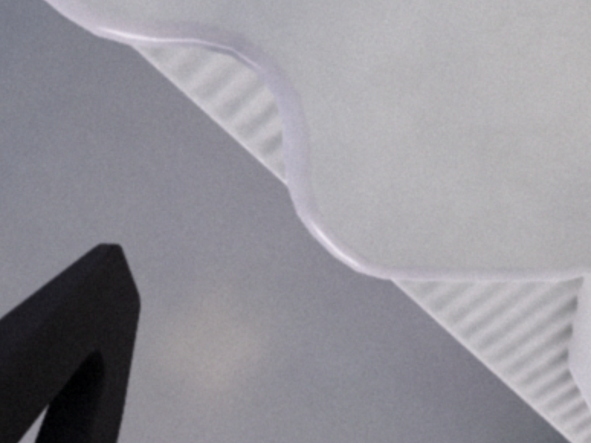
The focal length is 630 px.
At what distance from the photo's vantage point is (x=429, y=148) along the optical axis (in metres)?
0.086

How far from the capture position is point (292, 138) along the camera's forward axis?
8.8 cm

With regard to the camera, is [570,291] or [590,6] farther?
[570,291]

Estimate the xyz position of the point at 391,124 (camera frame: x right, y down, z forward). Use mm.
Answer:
(13, -13, 84)

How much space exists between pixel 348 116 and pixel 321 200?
13 millimetres

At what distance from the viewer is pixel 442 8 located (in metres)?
0.077

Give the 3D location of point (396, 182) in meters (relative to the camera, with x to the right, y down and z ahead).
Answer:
(0.014, -0.006, 0.088)

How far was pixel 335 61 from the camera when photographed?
0.267 feet

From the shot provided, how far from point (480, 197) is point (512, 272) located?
0.046 feet

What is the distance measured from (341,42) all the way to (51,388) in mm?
54

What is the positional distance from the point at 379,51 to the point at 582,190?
3.6cm

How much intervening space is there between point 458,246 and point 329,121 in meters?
0.027

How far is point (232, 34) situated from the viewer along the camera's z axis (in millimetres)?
81

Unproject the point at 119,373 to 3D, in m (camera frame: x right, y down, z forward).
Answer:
(-0.025, 0.022, 0.095)

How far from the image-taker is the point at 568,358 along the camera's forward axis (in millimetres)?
161

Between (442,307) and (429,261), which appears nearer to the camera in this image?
(429,261)

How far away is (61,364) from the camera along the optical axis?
0.078 m

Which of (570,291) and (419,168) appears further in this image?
(570,291)

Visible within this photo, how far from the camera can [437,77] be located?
8.1 centimetres

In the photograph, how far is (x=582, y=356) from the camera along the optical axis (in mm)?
151
